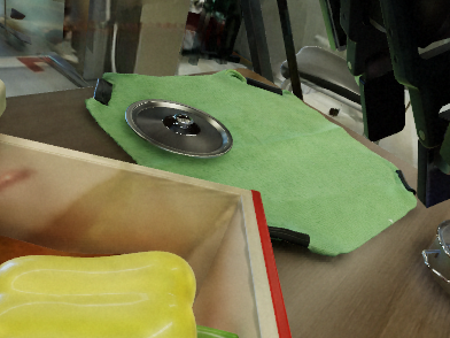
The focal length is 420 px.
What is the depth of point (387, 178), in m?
0.469
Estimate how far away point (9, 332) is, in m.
0.101
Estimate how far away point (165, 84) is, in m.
0.460
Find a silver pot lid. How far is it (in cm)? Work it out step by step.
Position in the image: (183, 121)
Opposite edges: (126, 111), (231, 146)
Size in pixels = sqrt((231 - 126)^2 + (146 - 111)^2) = 111 px
Actual size: about 9.7 cm
Distance = focal length * actual size / size in pixels = 420 * 9.7 / 111 = 36.7 cm
